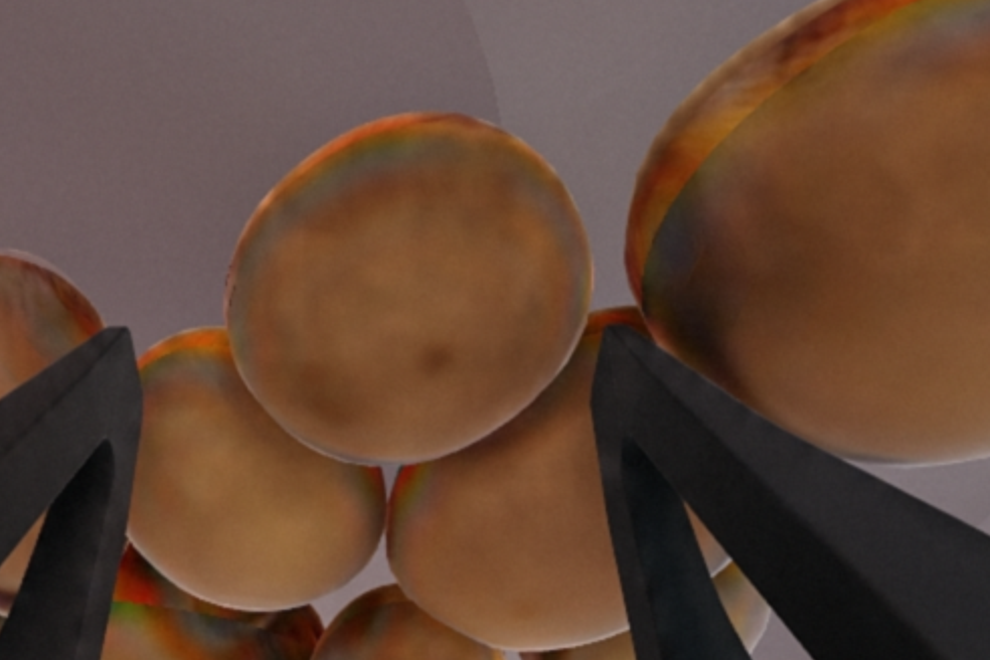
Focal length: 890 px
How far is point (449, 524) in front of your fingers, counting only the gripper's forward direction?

0.7 cm ahead.

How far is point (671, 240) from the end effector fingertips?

Estimated at 4.3 cm.

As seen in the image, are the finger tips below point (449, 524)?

No.

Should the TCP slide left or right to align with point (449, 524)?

Pretty sure it's right.

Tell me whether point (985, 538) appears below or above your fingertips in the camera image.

In the camera image, point (985, 538) is below the fingertips.

